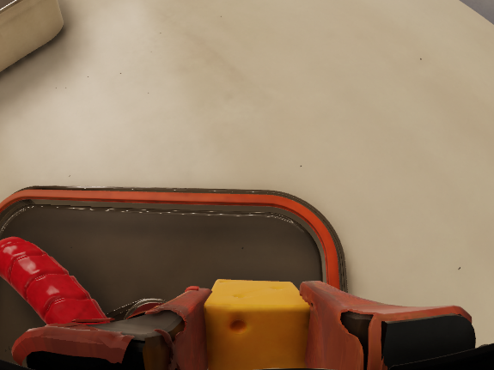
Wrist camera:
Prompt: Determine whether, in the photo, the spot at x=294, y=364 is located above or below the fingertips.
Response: In the photo, the spot at x=294, y=364 is below the fingertips.

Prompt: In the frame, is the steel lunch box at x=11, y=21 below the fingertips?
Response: No.

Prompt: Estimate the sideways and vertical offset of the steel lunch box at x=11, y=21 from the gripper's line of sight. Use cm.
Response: Translate 21.3 centimetres left and 18.4 centimetres up.

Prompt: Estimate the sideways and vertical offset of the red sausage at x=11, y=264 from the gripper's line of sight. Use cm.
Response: Translate 12.5 centimetres left and 0.5 centimetres up.

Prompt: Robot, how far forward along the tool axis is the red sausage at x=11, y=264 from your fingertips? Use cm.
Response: Around 2.0 centimetres to go.

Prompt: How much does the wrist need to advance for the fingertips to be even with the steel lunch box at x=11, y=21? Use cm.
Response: Looks like 10.8 centimetres.

